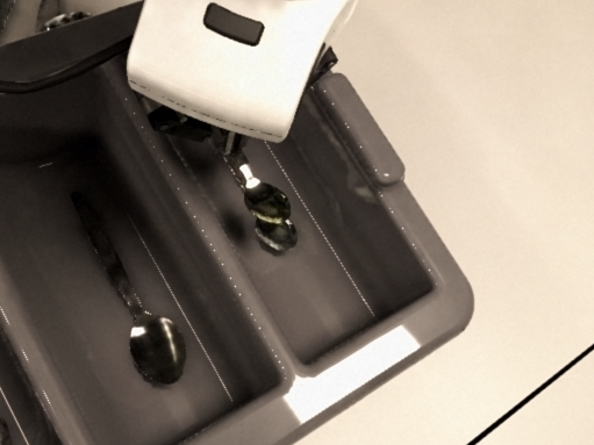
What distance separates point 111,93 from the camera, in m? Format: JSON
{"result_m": 0.427}
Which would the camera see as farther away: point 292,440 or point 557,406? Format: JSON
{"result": "point 557,406"}
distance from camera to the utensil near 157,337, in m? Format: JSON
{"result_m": 0.444}
